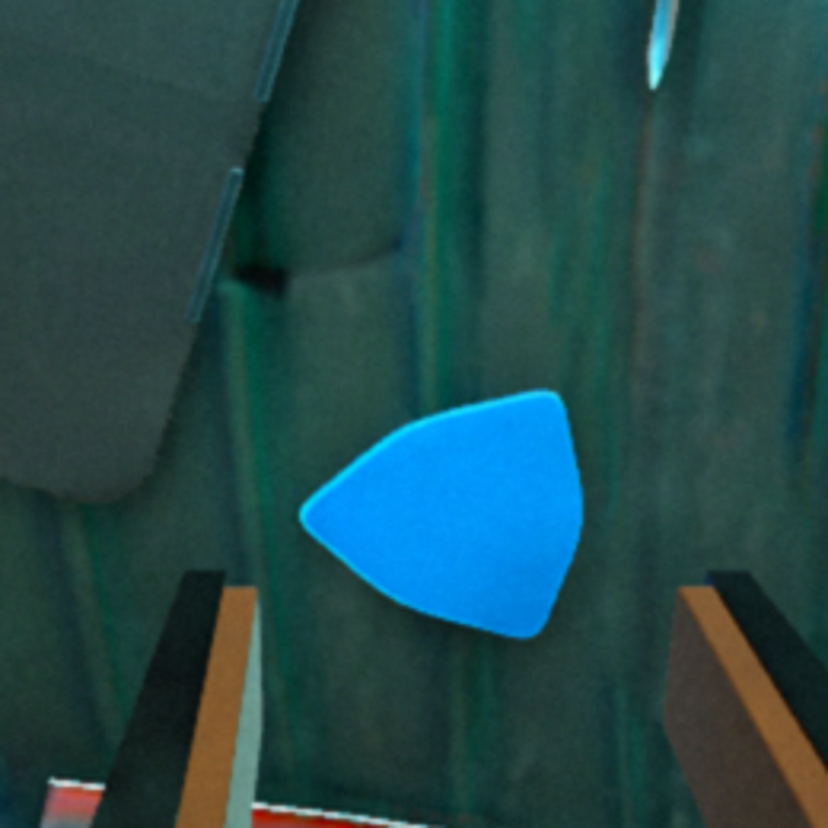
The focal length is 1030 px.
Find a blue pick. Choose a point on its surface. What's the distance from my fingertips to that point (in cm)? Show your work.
Where the fingertips would meet: pixel (464, 654), depth ≈ 9.4 cm
Blue pick: pixel (492, 527), depth ≈ 11.7 cm
Ahead = object depth - fingertip depth = 11.7 - 9.4 = 2.3 cm
Right of the fingertips ≈ 0.6 cm
Down from the fingertips ≈ -0.7 cm
Total distance = √(ahead² + right² + down²) = √(2.3² + 0.6² + (-0.7)²) = 2.5 cm
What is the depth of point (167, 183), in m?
0.105
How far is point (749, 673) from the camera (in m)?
0.080
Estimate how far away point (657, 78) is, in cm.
10.0
